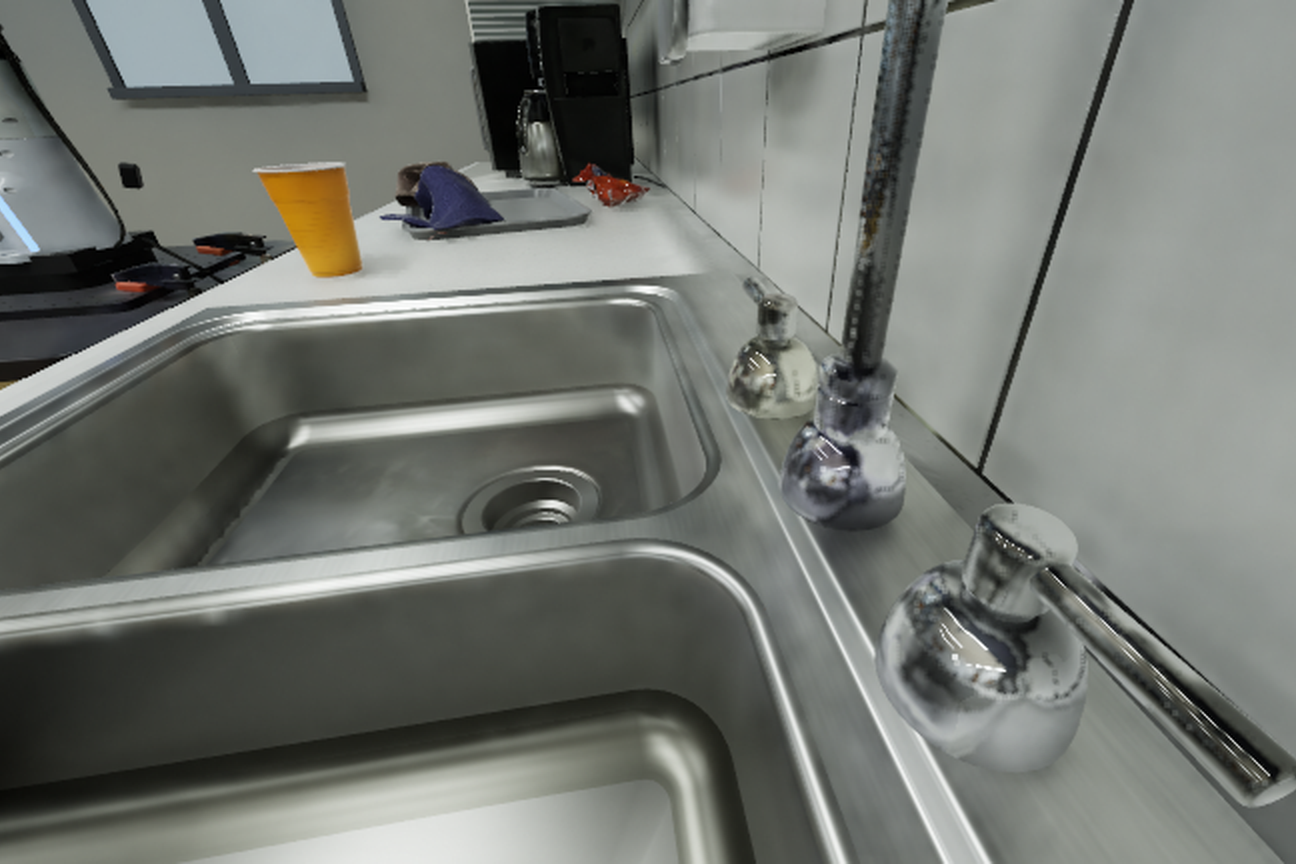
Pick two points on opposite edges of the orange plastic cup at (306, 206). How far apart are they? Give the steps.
Actual span ≈ 13.8 cm
Edges: (299, 164), (319, 277)
Apparent span = √((319 − 299)² + (277 − 164)²) = 115 px
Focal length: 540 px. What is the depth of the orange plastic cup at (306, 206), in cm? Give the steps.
Distance from the camera = focal length × actual span ÷ apparent span = 540 × 13.8 ÷ 115 = 64.8 cm
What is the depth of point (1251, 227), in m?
0.149
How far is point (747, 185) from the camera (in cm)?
62.6
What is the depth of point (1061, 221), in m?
0.211
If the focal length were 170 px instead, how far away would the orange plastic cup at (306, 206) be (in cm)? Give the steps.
Distance from the camera = focal length × actual span ÷ apparent span = 170 × 13.8 ÷ 115 = 20.4 cm
